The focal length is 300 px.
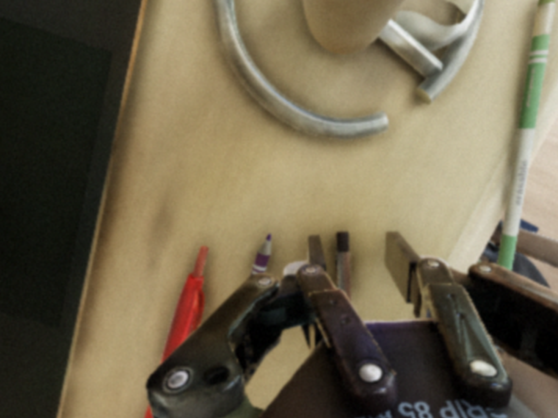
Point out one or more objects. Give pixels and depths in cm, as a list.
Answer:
- pen (342, 273): 17.5 cm
- paper towel holder (373, 129): 15.6 cm
- long tube (361, 14): 10.8 cm

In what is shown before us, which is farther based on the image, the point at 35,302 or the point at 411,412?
the point at 35,302

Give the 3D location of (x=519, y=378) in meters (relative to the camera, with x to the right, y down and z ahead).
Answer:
(0.059, 0.041, 0.071)

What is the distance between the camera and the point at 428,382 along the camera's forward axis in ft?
0.23

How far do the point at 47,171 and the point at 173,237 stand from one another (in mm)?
70

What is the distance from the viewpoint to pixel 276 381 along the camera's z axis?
0.650 ft

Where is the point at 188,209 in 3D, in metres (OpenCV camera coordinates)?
(-0.052, 0.000, 0.181)

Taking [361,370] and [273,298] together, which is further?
[273,298]

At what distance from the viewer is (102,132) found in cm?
16.1

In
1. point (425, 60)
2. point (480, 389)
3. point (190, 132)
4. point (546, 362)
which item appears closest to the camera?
point (480, 389)

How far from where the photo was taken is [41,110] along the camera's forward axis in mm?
160

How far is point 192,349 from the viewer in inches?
3.46

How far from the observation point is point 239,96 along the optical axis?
167 mm

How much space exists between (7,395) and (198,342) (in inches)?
7.21

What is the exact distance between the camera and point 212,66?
165 mm

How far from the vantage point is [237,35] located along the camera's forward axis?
0.15 m

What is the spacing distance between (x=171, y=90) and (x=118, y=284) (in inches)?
4.69

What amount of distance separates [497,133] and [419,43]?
0.226ft
